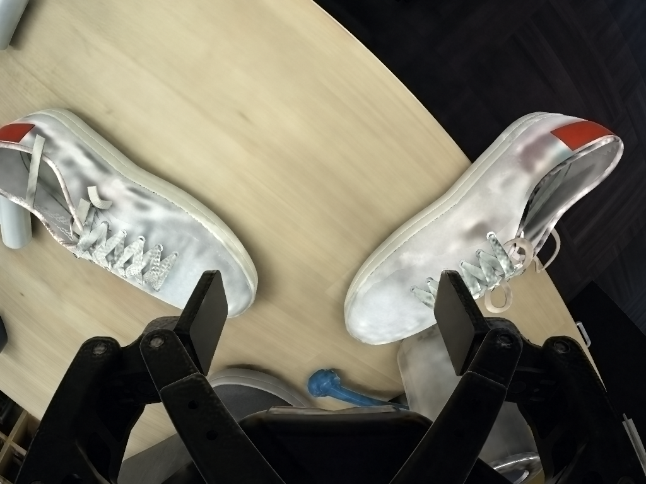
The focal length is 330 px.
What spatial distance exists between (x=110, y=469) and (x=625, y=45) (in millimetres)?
1783

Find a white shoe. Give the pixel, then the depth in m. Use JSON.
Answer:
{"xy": [396, 302], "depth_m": 0.234}

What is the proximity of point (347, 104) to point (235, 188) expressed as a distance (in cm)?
9.8

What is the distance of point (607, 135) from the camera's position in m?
0.14

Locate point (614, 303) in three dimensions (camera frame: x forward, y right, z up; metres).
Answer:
(1.187, 1.437, -0.304)

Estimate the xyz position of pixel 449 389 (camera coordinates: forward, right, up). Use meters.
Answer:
(0.227, 0.097, -0.113)

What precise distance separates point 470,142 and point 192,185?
107.2 centimetres

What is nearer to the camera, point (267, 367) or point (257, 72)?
point (257, 72)

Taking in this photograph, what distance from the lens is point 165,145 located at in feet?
0.71

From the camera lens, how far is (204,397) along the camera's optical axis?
6.3 cm

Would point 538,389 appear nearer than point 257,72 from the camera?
Yes

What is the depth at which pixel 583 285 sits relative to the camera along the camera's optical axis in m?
1.38

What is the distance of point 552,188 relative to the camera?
21.2cm

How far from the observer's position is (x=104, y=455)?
0.214 feet

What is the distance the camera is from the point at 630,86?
901 millimetres

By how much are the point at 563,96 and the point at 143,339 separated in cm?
142.8

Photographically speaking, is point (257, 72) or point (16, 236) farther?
point (16, 236)

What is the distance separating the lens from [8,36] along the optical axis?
147 mm
